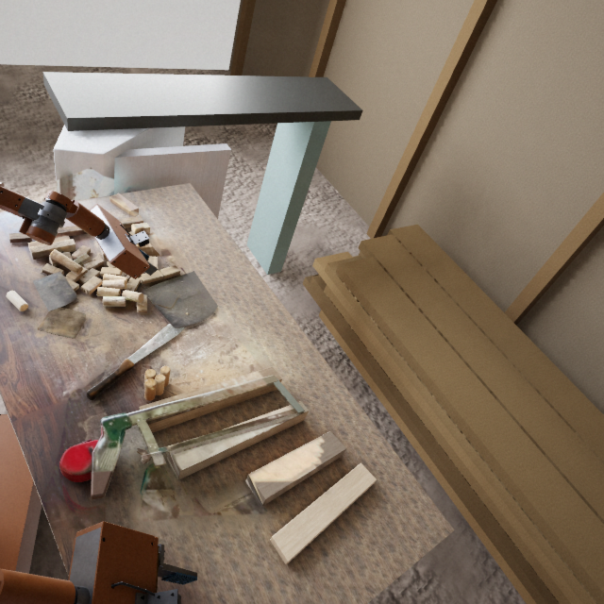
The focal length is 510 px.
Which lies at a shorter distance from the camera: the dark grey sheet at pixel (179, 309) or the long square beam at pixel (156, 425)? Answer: The long square beam
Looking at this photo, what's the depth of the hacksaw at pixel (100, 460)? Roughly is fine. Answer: 88 cm
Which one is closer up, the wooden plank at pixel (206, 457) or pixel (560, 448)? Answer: The wooden plank at pixel (206, 457)
